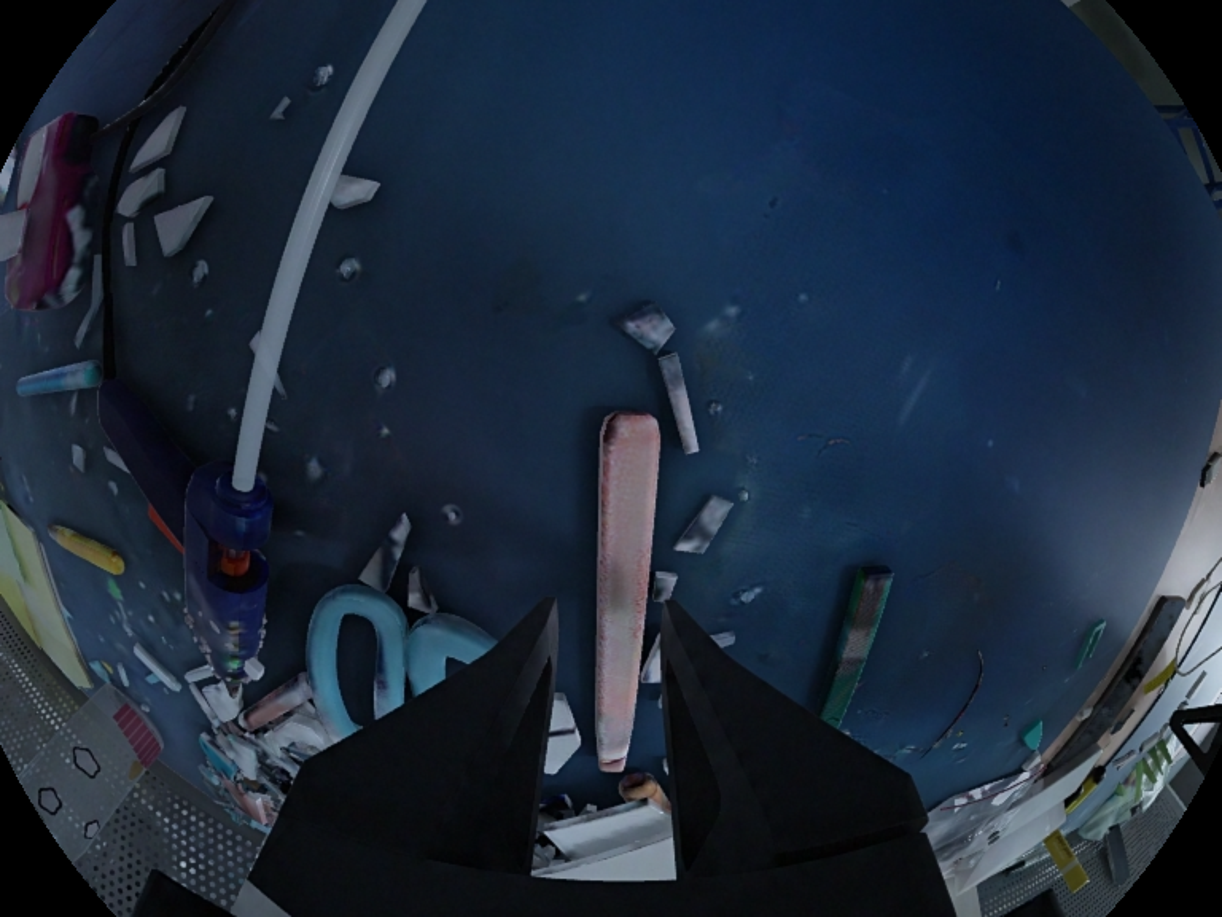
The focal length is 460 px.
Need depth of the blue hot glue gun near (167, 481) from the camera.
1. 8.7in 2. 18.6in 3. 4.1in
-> 3.
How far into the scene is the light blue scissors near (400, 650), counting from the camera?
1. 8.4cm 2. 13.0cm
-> 2.
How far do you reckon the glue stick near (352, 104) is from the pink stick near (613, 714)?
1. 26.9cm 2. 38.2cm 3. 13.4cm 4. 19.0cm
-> 4.
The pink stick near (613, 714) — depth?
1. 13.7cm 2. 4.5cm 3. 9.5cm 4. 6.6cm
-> 1.
